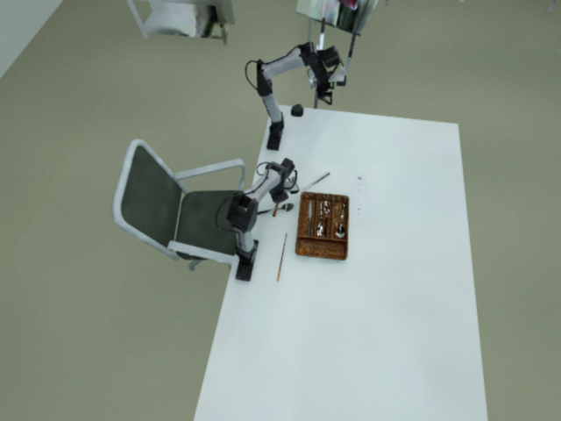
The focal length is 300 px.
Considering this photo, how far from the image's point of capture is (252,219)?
3.446ft

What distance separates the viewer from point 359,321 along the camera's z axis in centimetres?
127.8

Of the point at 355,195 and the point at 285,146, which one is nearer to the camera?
the point at 355,195

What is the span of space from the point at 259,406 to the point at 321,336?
360mm

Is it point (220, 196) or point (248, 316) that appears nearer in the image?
point (248, 316)

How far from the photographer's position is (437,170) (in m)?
1.588

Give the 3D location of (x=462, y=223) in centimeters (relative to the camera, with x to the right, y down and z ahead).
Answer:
(89.3, 6.2, 145.5)

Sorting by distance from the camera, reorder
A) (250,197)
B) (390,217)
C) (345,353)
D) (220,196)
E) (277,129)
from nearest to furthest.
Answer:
(250,197)
(345,353)
(390,217)
(277,129)
(220,196)

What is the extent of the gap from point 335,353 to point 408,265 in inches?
20.47

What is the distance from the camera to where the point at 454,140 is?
166.7 centimetres

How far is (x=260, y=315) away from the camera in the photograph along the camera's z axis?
1303mm

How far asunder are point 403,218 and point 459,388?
731 millimetres

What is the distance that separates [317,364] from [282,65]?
1.254m

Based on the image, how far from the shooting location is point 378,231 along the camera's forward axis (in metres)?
1.452

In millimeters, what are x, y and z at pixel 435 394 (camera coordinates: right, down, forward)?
(603, 716, 1156)

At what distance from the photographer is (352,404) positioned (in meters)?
1.150

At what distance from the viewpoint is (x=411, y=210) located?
1.494 metres
